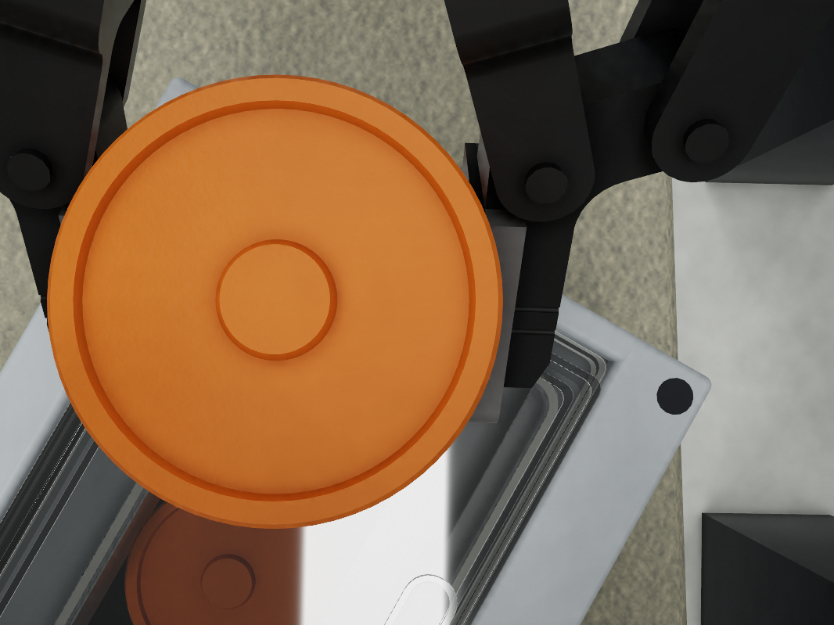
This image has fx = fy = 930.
Please estimate the fingertips' distance from the orange cylinder. Roughly is fine. Answer in a sentence.
From the fingertips, the distance to the orange cylinder comes to 1 in.

Which way is the spot at pixel column 795, row 34, left or right of the gripper jaws? Answer in a sentence.
Compared with the jaws, the spot at pixel column 795, row 34 is off to the right.

Lateral offset direction of the spot at pixel column 85, row 159 relative to the TCP: left or right? Answer in a sentence.
With respect to the fingers, the spot at pixel column 85, row 159 is located on the left.

